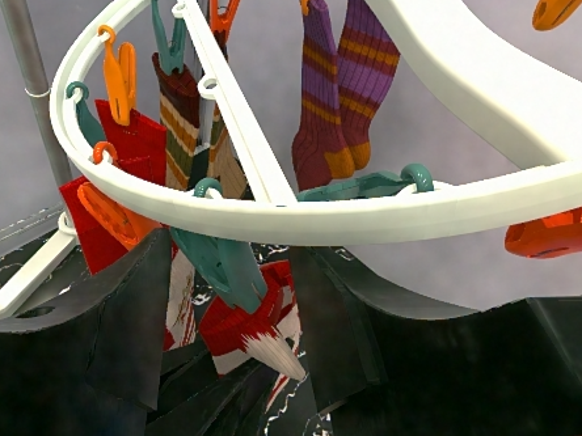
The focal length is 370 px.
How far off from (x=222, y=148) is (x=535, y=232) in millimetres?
368

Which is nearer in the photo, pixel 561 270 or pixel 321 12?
pixel 321 12

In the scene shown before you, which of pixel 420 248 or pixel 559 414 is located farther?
pixel 420 248

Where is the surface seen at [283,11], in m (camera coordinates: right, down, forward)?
(-0.017, -0.286, 0.533)

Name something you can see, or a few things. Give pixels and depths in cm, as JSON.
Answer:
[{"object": "purple striped sock", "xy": [308, 151], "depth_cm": 50.5}, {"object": "white oval hanger", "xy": [486, 73], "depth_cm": 12.1}]

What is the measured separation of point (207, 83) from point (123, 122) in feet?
0.54

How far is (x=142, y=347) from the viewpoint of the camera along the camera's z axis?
0.10 m

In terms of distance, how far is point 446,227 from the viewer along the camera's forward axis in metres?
0.10

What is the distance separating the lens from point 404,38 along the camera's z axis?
0.481ft

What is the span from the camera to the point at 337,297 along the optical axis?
0.300 feet

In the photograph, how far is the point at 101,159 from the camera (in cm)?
14.5

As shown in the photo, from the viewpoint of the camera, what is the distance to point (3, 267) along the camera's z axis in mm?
486

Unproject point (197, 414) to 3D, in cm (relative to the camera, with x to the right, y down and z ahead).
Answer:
(-3.8, 7.9, 14.1)

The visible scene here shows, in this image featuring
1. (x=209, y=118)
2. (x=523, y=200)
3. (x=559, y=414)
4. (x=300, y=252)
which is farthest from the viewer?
(x=209, y=118)

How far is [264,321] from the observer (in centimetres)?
16.3

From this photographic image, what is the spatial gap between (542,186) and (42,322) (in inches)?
4.28

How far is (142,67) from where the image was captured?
571 millimetres

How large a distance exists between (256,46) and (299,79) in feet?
0.30
